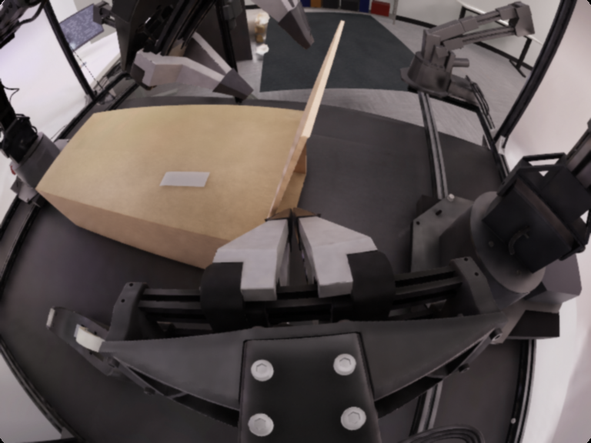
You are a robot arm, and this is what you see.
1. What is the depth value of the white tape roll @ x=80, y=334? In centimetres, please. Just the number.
20.8
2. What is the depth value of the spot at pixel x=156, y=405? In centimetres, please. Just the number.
22.6
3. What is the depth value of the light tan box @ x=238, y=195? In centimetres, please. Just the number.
22.7
